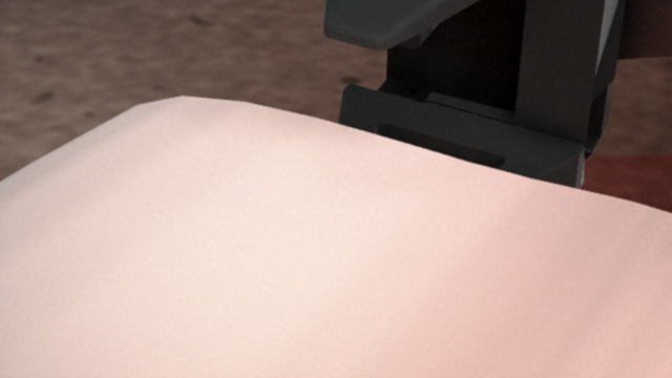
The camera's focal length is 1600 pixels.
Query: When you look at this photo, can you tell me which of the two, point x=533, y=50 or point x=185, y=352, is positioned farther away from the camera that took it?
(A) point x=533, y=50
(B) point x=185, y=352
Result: (A) point x=533, y=50
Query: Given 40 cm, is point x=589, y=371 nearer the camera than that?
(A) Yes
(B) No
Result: (A) Yes
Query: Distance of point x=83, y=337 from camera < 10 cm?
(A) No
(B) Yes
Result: (A) No
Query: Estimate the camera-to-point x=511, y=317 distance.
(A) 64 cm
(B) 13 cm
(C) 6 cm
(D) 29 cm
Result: (D) 29 cm
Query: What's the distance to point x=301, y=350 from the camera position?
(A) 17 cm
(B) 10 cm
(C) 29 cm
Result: (C) 29 cm
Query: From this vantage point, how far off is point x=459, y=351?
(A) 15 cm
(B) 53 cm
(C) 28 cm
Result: (C) 28 cm
